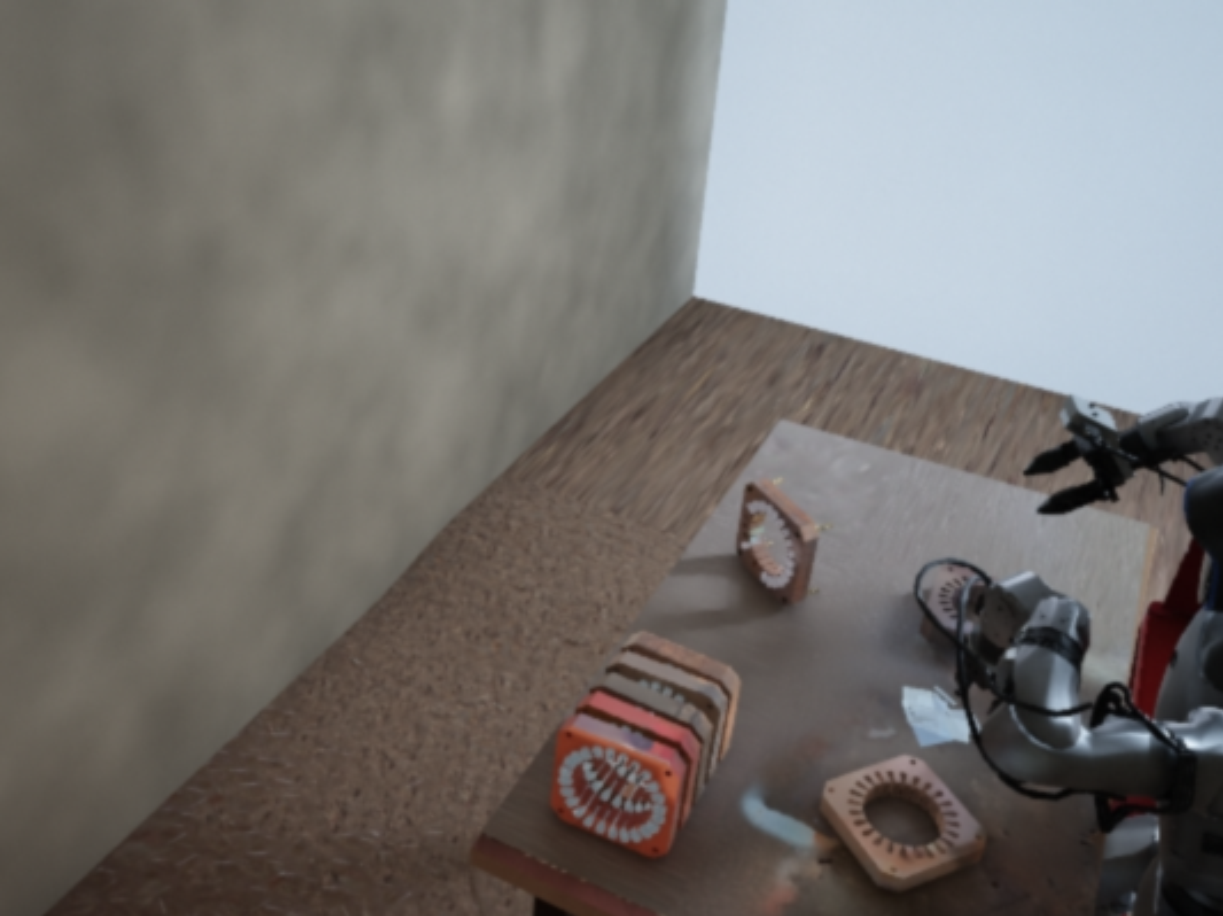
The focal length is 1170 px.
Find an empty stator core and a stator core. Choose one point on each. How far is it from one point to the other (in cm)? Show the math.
Empty stator core: at (918, 864), depth: about 114.9 cm
Stator core: at (719, 671), depth: about 121.3 cm
Gap across the image: about 25.7 cm
Depth gap = 121.3 - 114.9 = 6.4 cm
Distance = sqrt(gap across the image^2 + depth gap^2) = sqrt(25.7^2 + 6.4^2) = 26.5 cm
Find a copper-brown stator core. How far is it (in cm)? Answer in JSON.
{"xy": [797, 570], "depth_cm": 144.9}
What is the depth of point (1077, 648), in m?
1.053
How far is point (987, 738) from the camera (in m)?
1.010
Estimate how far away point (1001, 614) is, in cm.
112.4
